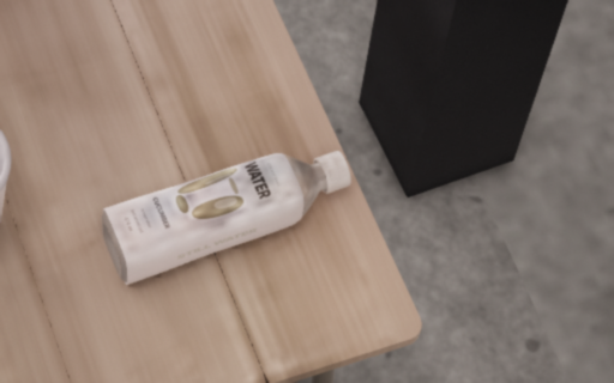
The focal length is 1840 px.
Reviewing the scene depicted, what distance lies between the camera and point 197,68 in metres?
1.697

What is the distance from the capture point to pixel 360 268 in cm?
161.0

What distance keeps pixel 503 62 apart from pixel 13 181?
58.4 cm

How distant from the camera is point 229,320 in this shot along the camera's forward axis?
1.578 meters

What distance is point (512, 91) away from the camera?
2024 millimetres

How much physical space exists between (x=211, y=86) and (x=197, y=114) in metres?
0.032

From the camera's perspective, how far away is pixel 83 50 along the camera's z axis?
1.698 meters

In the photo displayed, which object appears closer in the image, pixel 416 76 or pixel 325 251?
pixel 325 251

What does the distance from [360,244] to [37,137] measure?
306mm

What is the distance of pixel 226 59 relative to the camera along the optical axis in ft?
5.591

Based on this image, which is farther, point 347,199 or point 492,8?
point 492,8

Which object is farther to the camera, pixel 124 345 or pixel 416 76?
pixel 416 76

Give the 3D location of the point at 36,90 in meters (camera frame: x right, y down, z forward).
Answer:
(-0.246, -0.092, 1.674)

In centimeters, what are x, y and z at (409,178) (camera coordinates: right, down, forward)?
(11.8, -1.5, 212.2)

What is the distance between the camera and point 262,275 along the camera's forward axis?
5.250ft

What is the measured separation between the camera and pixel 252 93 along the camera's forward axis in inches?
66.46

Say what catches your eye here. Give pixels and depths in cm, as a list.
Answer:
- white water bottle (185, 223): 155.7 cm

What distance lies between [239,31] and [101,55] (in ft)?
0.429
